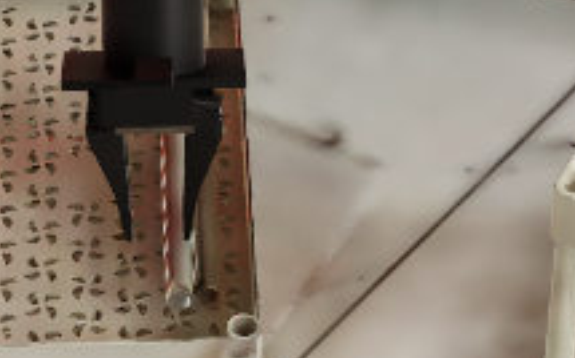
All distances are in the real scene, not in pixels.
The distance of the spot at pixel (164, 94) from the spot at pixel (44, 191) is about 0.21 m.
The distance of the spot at pixel (234, 209) from the spot at pixel (159, 260) is about 0.06 m.
The distance of the spot at pixel (46, 209) from the spot at pixel (183, 73) is about 0.15 m.
The estimated depth of the spot at pixel (159, 260) from the camera is 1.99 m.
Relative to the camera, the spot at pixel (234, 209) sits at a depth of 2.02 m.
